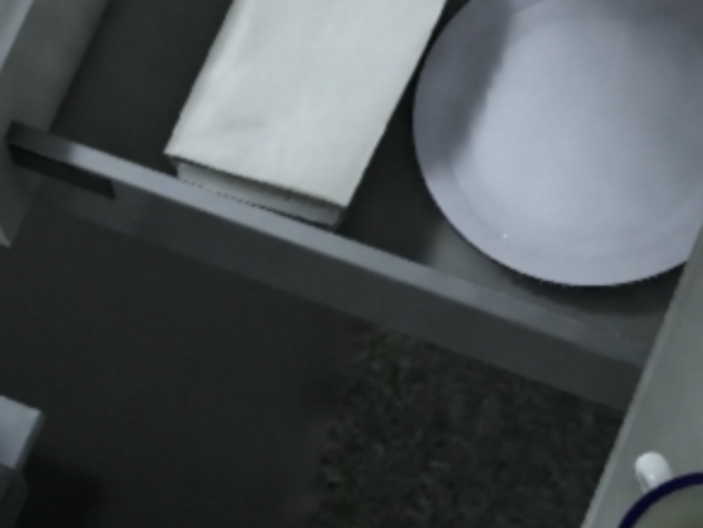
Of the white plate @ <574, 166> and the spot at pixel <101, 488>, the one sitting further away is the spot at pixel <101, 488>.
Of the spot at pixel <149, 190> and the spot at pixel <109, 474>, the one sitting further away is the spot at pixel <109, 474>.
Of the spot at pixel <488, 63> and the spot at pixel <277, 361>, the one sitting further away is the spot at pixel <277, 361>.
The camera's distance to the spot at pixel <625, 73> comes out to 2.01 m.
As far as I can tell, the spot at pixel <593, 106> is 2.01 m from the camera.
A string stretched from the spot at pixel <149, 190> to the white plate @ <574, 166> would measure 0.23 m.
